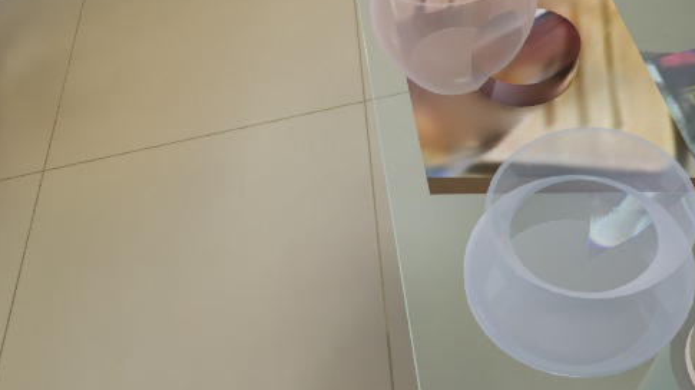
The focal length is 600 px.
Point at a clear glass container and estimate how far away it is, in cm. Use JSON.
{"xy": [581, 277], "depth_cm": 31.3}
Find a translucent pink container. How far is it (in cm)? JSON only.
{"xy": [446, 16], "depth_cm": 30.3}
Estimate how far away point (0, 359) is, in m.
0.895
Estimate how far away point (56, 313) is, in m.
0.913
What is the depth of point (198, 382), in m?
0.807
